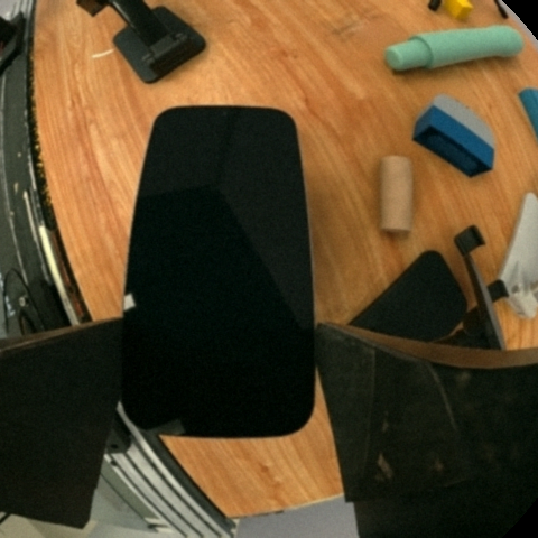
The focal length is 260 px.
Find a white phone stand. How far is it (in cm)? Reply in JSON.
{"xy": [519, 283], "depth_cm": 12.5}
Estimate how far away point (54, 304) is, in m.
0.211
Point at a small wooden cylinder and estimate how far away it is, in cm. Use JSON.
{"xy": [401, 222], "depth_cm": 14.2}
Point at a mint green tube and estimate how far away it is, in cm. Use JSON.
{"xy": [430, 48], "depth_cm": 11.3}
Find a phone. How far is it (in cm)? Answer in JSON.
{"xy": [188, 281], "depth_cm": 9.0}
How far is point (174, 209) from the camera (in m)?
0.097
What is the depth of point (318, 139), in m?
0.168
